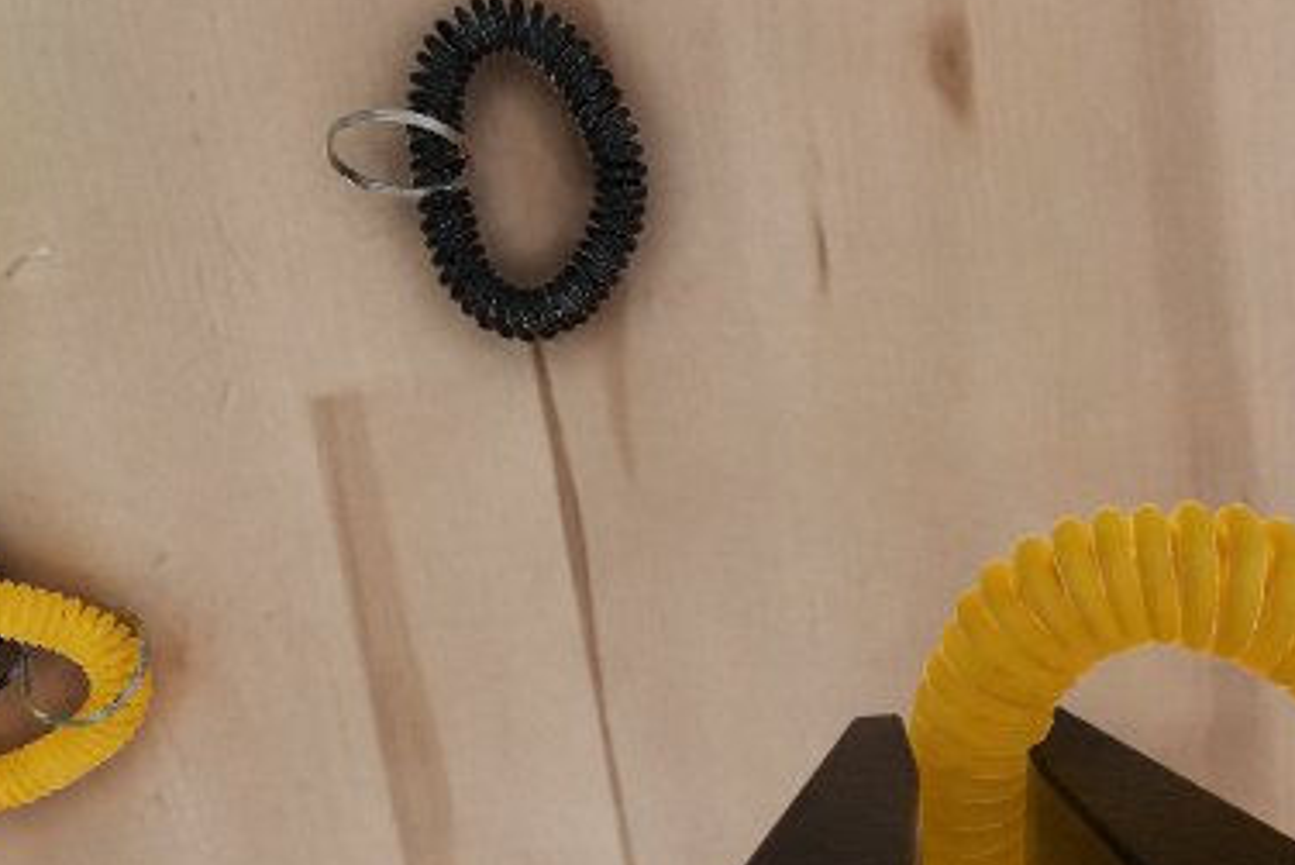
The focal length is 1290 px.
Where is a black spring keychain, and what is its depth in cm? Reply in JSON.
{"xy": [590, 101], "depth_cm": 22.8}
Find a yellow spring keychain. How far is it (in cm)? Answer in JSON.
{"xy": [105, 711], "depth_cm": 23.8}
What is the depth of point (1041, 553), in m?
0.09
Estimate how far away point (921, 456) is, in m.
0.25
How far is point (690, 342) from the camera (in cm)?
24.7
